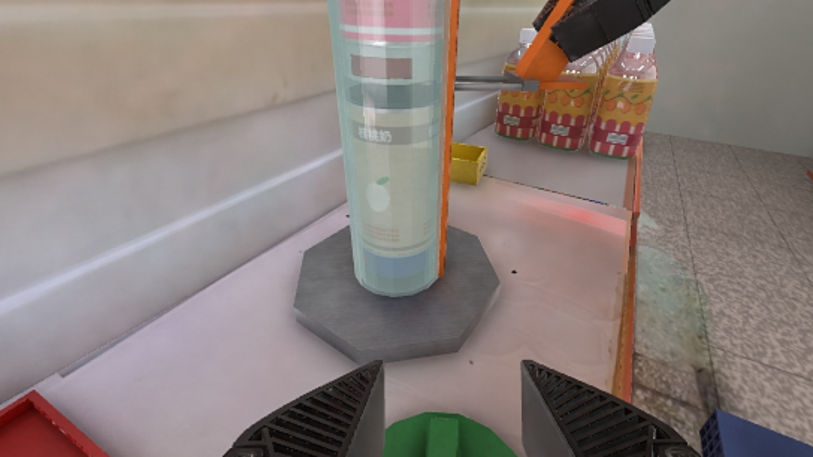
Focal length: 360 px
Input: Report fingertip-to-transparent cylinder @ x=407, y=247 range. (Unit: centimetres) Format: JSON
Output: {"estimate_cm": 13.7}
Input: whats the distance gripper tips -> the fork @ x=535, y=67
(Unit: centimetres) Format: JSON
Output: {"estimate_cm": 19.8}
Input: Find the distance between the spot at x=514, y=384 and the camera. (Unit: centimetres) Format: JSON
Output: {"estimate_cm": 22.9}
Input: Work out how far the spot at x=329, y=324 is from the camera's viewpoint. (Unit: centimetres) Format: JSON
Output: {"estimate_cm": 24.4}
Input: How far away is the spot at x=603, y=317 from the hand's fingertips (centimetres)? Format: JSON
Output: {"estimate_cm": 20.5}
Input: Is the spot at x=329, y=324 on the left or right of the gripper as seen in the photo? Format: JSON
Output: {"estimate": "left"}
